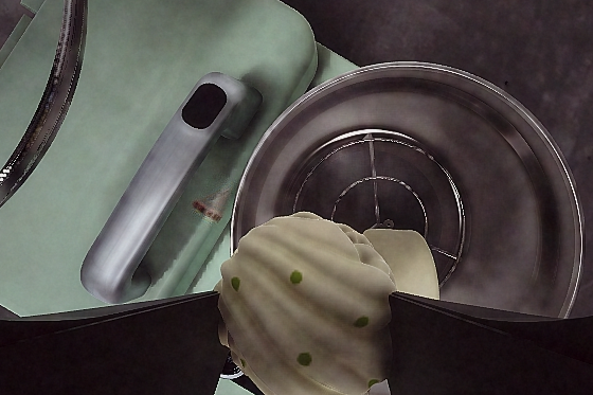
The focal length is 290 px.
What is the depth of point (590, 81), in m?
0.278
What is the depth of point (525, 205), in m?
0.155
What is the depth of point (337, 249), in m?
0.079
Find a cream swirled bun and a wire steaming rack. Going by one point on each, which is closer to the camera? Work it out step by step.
Cream swirled bun: pixel (319, 348), depth ~ 7.1 cm
Wire steaming rack: pixel (371, 138), depth ~ 18.5 cm
Comparison: 7.1 < 18.5
Closer to the camera: cream swirled bun
